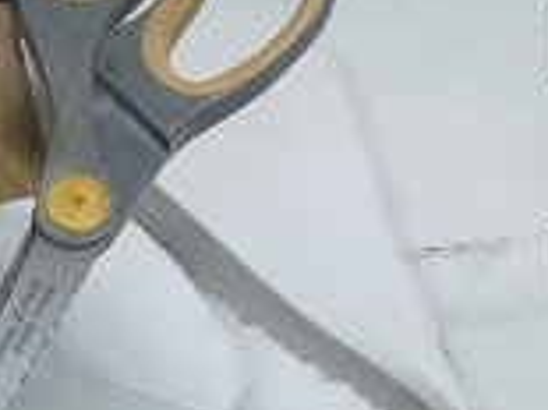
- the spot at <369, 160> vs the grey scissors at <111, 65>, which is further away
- That would be the spot at <369, 160>.
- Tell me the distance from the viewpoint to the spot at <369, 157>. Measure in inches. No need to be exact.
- Somewhere near 43 inches.
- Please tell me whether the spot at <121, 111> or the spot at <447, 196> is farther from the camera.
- Probably the spot at <447, 196>.
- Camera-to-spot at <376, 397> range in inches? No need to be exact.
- About 41 inches.
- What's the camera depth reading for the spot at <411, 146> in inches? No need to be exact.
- That's 43 inches.
